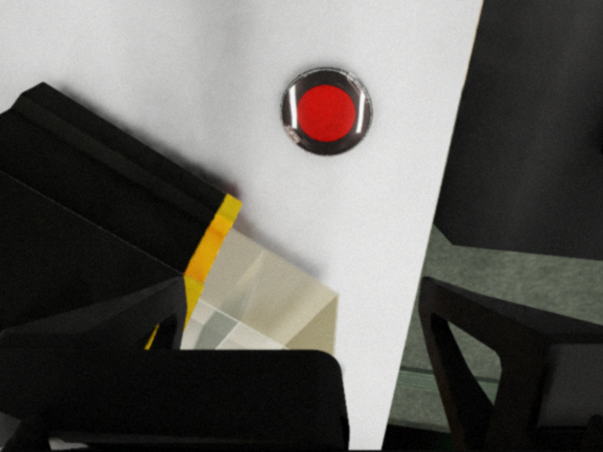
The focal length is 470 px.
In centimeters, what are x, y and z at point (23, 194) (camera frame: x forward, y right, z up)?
(24.7, -14.8, 1.7)

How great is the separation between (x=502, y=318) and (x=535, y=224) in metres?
0.908

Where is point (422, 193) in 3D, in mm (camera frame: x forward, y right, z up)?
(348, 89, 24)

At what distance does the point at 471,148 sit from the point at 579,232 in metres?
0.284

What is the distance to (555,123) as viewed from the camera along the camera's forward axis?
80.9 cm

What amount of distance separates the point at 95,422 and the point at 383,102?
0.277 m

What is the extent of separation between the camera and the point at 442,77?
0.300 metres

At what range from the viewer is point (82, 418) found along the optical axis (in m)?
0.079

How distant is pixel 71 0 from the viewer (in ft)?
0.995

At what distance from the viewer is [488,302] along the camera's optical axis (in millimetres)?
125

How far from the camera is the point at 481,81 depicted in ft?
2.579

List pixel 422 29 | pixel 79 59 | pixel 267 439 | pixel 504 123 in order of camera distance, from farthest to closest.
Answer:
pixel 504 123 > pixel 79 59 > pixel 422 29 > pixel 267 439

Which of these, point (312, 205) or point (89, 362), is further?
point (312, 205)

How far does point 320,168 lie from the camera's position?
348 mm

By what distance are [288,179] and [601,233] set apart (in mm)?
809

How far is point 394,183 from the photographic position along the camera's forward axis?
1.135 feet

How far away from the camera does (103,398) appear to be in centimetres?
8.2

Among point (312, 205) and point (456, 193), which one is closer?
point (312, 205)

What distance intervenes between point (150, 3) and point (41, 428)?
288 millimetres

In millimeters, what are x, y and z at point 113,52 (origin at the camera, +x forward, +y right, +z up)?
(319, -129, 119)

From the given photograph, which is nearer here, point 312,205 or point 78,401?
point 78,401

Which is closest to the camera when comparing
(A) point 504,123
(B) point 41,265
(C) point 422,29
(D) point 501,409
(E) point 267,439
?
(E) point 267,439

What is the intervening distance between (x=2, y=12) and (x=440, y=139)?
31.0 centimetres
